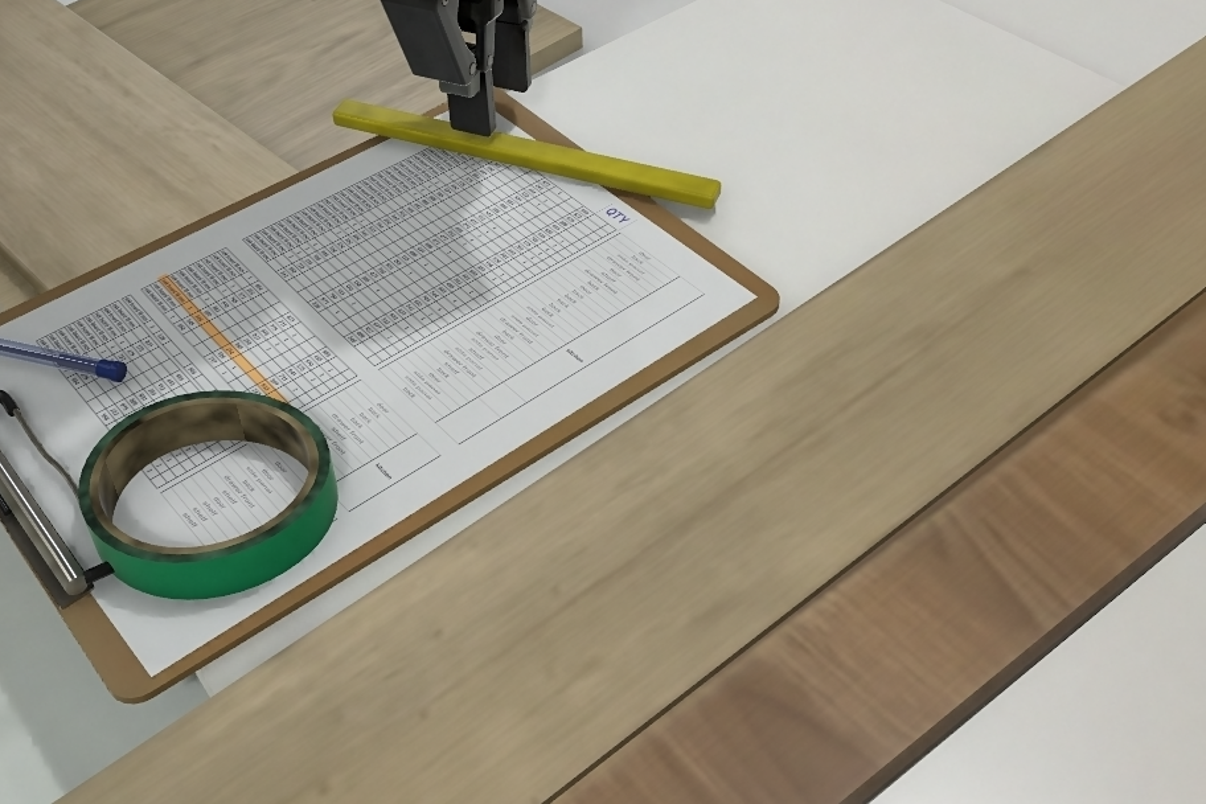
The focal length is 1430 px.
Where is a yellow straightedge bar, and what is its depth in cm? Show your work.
Location: (590, 169)
Opposite edges: (334, 110), (719, 196)
Span in pixels = √((719 − 334)² + (196 − 110)²) = 394 px
Actual span ≈ 20.5 cm
Distance = focal length × actual span ÷ span in pixels = 1430 × 20.5 ÷ 394 = 74.4 cm
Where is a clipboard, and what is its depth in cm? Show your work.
Location: (532, 311)
Opposite edges: (12, 539), (591, 182)
Span in pixels = √((591 − 12)² + (539 − 182)²) = 680 px
Actual span ≈ 30.9 cm
Distance = focal length × actual span ÷ span in pixels = 1430 × 30.9 ÷ 680 = 65.0 cm
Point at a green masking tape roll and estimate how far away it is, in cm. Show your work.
Location: (103, 479)
Opposite edges: (86, 524), (331, 463)
Span in pixels = √((331 − 86)² + (524 − 463)²) = 252 px
Actual span ≈ 9.2 cm
Distance = focal length × actual span ÷ span in pixels = 1430 × 9.2 ÷ 252 = 52.2 cm
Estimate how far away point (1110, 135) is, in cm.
68.3
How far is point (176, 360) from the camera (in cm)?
61.6
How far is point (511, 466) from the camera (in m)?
0.564
